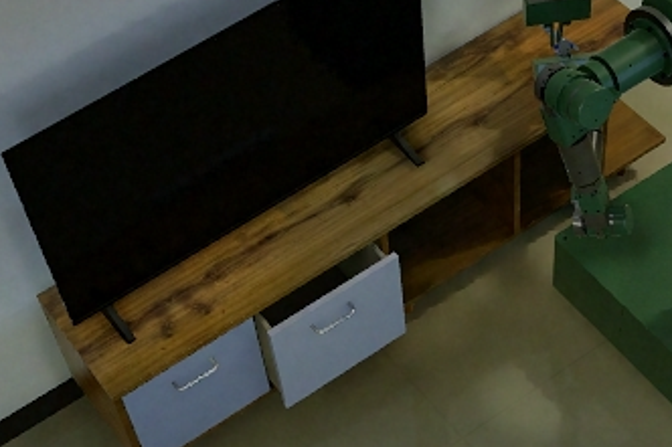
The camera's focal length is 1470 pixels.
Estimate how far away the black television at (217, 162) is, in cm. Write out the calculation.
Physical span ≈ 96.1 cm
Endpoints: (44, 259), (423, 48)
Apparent span = √((423 - 44)² + (259 - 48)²) = 434 px
Distance from the camera = focal length · physical span / apparent span = 1470 · 96.1 / 434 = 325.5 cm
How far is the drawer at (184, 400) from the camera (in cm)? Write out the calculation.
Physical span ≈ 33.4 cm
Endpoints: (135, 431), (260, 354)
Apparent span = √((260 - 135)² + (431 - 354)²) = 147 px
Distance from the camera = focal length · physical span / apparent span = 1470 · 33.4 / 147 = 334.0 cm
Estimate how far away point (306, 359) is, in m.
3.35
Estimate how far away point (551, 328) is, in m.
3.65
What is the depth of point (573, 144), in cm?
292.4
